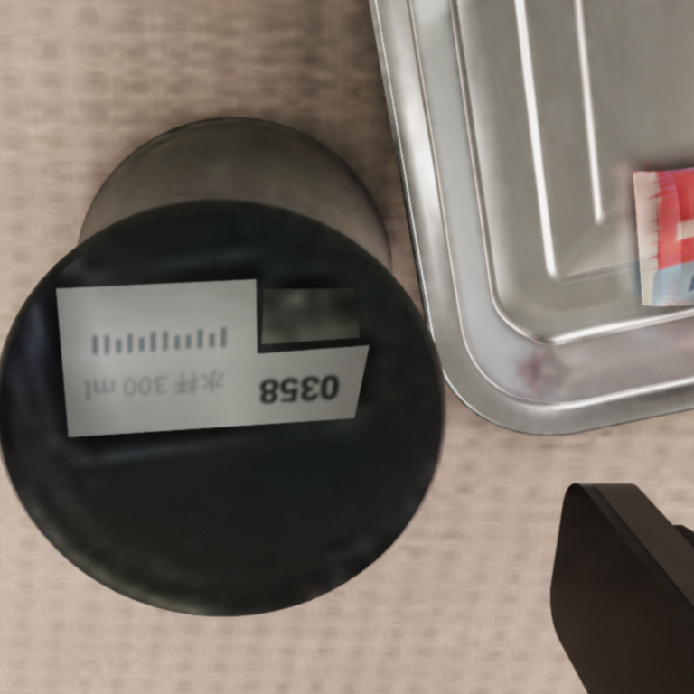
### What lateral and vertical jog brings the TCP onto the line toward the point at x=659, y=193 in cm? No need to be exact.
11 cm right / 2 cm up

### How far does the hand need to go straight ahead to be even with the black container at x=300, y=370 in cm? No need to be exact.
4 cm

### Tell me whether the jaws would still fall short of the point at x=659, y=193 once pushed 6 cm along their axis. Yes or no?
Yes

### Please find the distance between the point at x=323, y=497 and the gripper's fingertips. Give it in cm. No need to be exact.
4 cm

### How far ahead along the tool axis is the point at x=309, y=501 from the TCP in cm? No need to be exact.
4 cm

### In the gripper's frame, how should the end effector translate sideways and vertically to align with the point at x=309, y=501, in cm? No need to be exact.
1 cm right / 2 cm down

